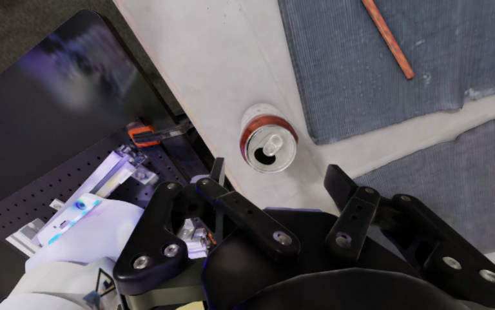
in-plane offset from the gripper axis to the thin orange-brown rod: right by 15.8 cm, up by 12.6 cm
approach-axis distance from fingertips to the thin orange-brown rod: 13.9 cm
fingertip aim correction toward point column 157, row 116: left by 17.8 cm, up by 0.7 cm
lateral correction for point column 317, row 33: right
